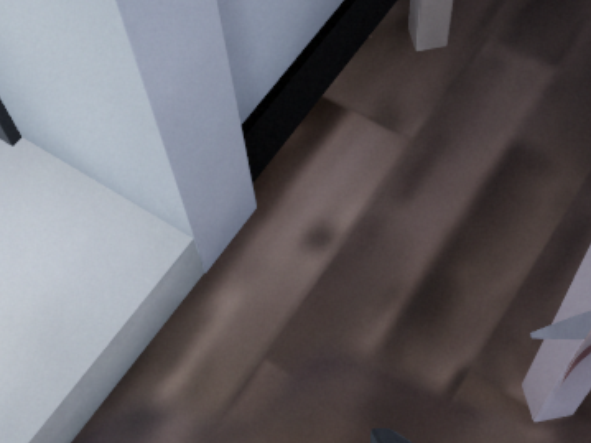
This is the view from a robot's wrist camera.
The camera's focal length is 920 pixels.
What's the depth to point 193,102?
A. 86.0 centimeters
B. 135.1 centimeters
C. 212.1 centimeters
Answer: A
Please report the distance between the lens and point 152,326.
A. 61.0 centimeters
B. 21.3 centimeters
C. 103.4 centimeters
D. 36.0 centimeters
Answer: C
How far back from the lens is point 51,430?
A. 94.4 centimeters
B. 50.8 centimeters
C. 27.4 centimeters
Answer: A
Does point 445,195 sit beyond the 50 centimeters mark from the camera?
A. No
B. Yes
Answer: B
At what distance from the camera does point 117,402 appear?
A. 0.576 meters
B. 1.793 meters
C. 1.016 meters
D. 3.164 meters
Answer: C
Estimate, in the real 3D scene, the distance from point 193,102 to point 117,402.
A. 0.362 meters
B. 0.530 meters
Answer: A
